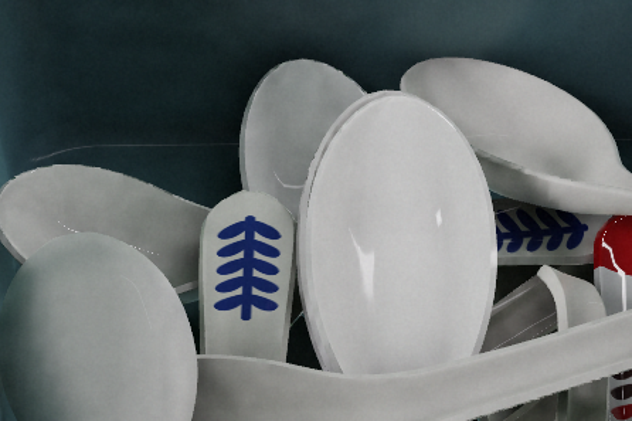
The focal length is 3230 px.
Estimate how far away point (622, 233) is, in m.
0.695
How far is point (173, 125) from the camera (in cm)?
75.3
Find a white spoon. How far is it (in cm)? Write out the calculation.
Location: (371, 275)
Endpoints: (306, 234), (495, 234)
Size in pixels = 495 - 306 = 189 px
Actual size ≈ 3.9 cm
Depth = focal length × actual size / size in pixels = 3230 × 3.9 / 189 = 66.7 cm
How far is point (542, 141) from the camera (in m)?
0.731
